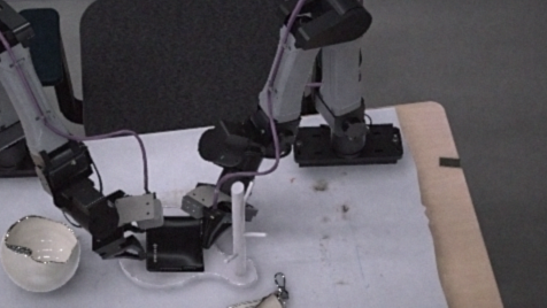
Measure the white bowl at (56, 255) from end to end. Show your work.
Physical span ≈ 13.3 cm
Endpoints: (1, 245), (77, 264)
Apparent span = √((77 - 1)² + (264 - 245)²) = 78 px
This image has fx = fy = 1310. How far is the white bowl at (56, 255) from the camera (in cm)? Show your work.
Depth = focal length · physical span / apparent span = 1310 · 13.3 / 78 = 223.4 cm
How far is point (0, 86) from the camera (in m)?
2.19
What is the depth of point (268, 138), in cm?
221.0
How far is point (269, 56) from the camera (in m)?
2.87
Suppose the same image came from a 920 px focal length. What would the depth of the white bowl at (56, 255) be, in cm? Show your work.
Depth = focal length · physical span / apparent span = 920 · 13.3 / 78 = 156.9 cm
